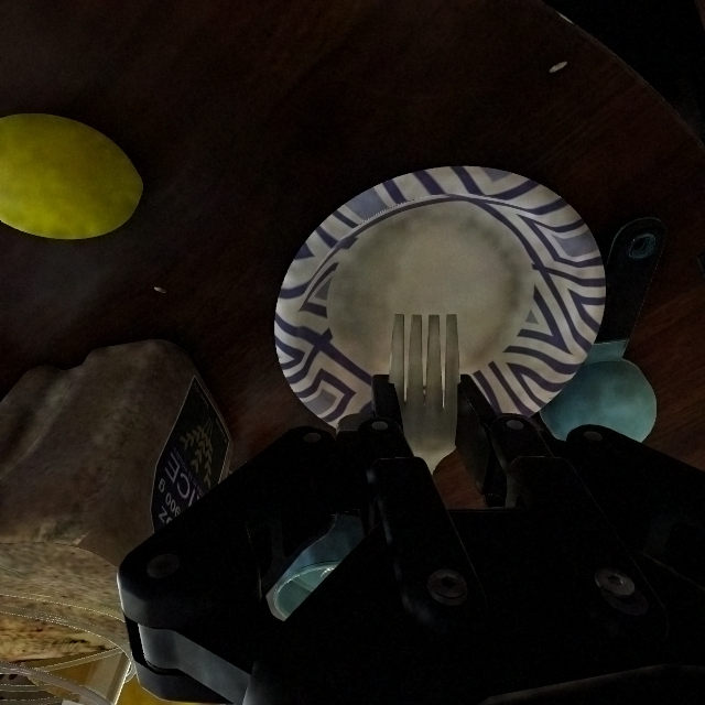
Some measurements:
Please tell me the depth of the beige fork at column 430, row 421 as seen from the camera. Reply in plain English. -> From the viewpoint of this photo, the beige fork at column 430, row 421 is 15.9 cm away.
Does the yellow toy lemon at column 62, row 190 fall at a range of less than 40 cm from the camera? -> yes
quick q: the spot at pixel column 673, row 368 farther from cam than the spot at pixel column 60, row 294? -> yes
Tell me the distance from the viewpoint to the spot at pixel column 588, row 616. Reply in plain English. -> The spot at pixel column 588, row 616 has a depth from the camera of 6.7 cm.
